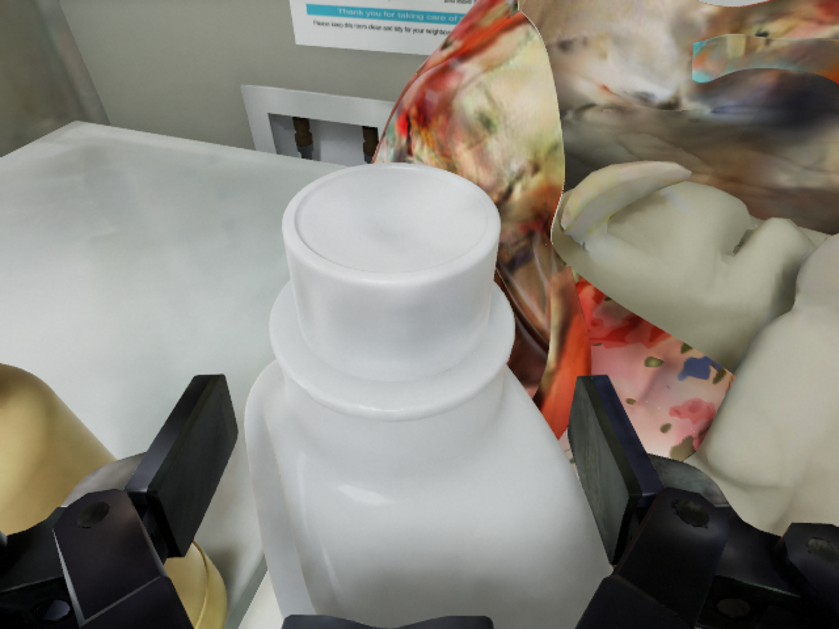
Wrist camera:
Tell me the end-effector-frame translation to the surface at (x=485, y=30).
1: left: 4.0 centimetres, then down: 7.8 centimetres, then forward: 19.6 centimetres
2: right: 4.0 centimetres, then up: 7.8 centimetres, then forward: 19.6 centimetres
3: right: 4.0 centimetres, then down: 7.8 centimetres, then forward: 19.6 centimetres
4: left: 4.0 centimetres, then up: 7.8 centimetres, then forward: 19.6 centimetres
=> 2
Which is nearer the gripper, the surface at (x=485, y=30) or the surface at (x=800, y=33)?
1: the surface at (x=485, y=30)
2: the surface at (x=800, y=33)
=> 1
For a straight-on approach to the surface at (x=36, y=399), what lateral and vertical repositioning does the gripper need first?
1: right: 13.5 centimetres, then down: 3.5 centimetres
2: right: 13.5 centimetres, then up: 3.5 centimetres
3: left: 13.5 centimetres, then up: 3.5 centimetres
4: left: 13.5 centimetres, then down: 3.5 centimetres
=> 4
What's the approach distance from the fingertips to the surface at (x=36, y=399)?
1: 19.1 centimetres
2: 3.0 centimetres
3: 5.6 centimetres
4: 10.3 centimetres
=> 2
